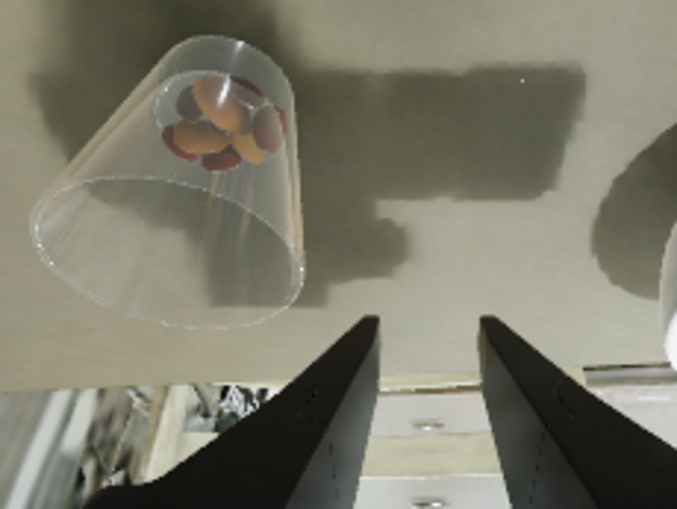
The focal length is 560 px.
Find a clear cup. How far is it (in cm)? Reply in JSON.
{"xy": [163, 163], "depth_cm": 14.0}
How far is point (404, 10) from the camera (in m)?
0.193
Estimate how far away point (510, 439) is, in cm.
11.2
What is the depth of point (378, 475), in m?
0.601
